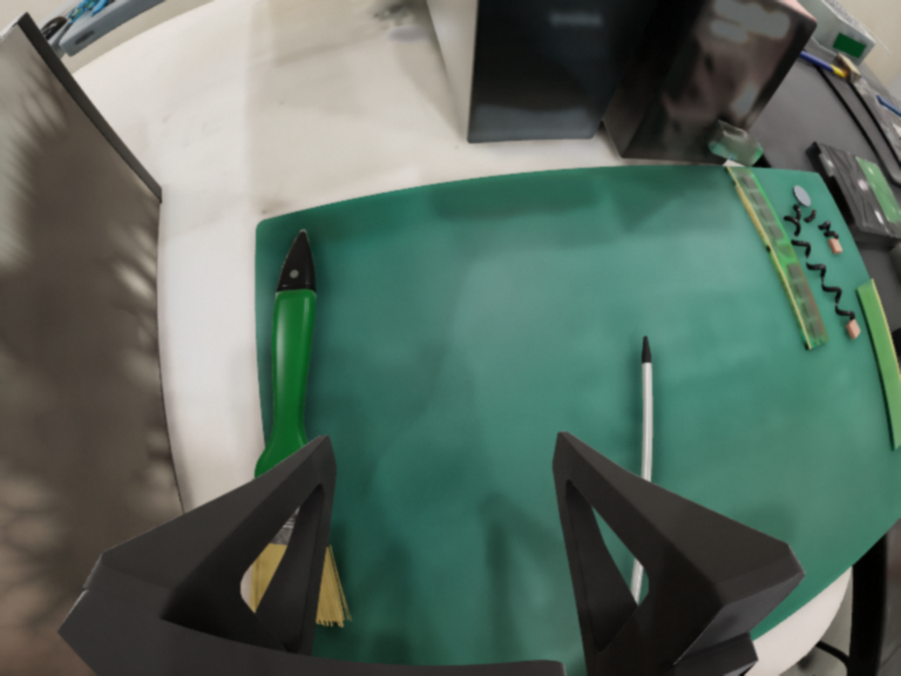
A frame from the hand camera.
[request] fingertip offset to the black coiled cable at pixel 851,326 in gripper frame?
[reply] 0.294 m right, 0.005 m up and 0.080 m forward.
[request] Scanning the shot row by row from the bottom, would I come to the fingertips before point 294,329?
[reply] Yes.
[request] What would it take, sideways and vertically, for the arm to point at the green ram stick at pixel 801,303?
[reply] 0.239 m right and 0.015 m up.
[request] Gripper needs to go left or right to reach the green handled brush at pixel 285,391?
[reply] Left.
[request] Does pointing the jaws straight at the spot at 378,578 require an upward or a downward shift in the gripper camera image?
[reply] Down.
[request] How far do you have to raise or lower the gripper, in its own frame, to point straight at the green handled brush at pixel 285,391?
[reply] 0.019 m down.
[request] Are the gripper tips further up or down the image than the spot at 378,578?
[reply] Up.
